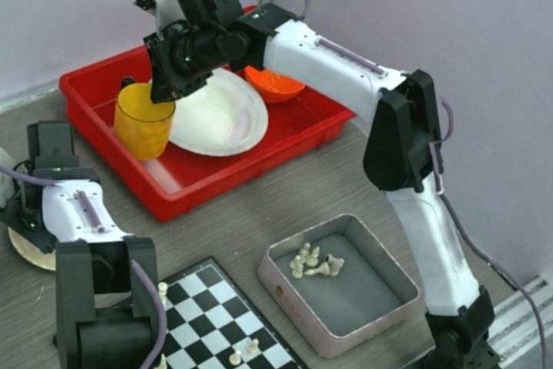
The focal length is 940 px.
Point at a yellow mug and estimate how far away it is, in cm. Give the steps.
Position in the image: (131, 126)
Endpoints: (115, 113), (171, 128)
Size in pixels = √((171 - 115)² + (128 - 113)²) = 58 px
Actual size ≈ 8.6 cm
Depth = focal length · actual size / size in pixels = 940 · 8.6 / 58 = 139.4 cm
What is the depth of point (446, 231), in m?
1.221
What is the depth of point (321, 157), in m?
1.617
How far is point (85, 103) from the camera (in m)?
1.452
